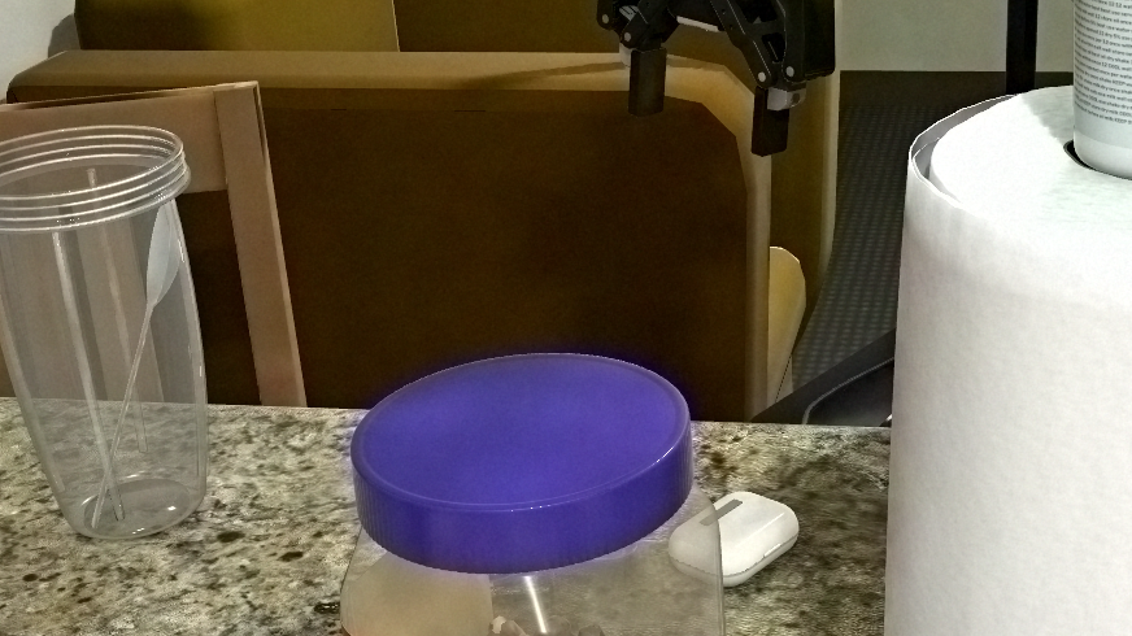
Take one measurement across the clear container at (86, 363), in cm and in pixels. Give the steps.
Physical size ≈ 20.3 cm
Opposite edges: (69, 127), (100, 539)
Size in pixels = √((100 - 69)² + (539 - 127)²) = 413 px
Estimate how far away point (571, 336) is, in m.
1.892
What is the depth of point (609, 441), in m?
0.571
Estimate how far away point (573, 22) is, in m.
2.487
